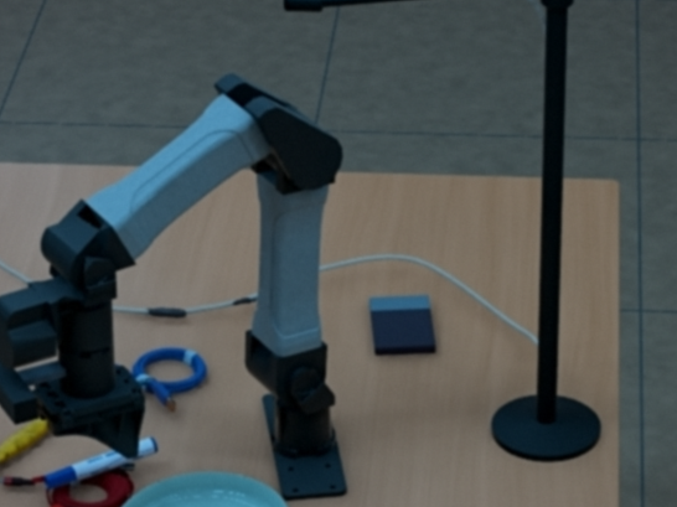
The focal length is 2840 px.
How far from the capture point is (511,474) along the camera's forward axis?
3.05 m

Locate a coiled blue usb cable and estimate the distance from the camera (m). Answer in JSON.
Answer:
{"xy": [155, 387], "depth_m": 3.166}

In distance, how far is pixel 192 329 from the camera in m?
3.31

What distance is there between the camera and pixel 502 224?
3507mm

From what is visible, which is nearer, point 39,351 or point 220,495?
point 39,351

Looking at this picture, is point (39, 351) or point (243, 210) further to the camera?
point (243, 210)

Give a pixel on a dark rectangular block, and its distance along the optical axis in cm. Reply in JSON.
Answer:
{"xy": [392, 315], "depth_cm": 330.6}

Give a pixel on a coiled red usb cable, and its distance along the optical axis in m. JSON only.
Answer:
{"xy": [112, 484], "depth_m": 3.031}

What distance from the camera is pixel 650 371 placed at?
14.991 ft

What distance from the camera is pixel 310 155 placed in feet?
9.41

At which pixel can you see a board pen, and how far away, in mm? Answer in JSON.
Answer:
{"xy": [149, 445], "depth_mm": 3048}

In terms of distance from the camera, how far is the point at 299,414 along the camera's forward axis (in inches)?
119.89

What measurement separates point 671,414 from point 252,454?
59.24 inches

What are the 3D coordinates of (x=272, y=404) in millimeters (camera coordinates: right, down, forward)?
(-74, 168, 3161)

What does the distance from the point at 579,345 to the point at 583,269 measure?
0.555 feet

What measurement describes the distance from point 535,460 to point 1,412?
59.7cm

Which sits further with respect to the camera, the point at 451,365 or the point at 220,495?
the point at 451,365

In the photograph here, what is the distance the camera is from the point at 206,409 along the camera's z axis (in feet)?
10.39

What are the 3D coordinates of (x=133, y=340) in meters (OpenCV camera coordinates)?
(-0.237, 0.100, 3.292)

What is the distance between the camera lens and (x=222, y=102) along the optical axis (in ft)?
9.37

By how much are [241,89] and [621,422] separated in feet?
5.65
